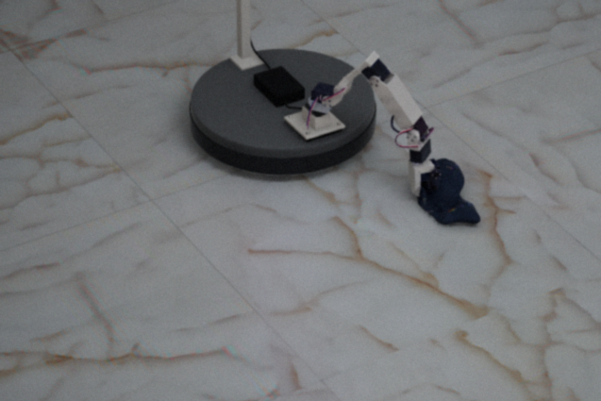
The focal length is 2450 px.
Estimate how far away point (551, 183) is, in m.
4.557
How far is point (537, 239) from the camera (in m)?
4.415
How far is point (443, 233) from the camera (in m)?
4.425
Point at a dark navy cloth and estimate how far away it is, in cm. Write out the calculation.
Location: (460, 209)
Edges: (420, 206), (462, 189)
Size in the image = √((462 - 420)² + (206 - 189)²) = 45 px
Physical size ≈ 8.6 cm
Depth = focal length · physical size / size in the image = 2450 · 8.6 / 45 = 468.2 cm
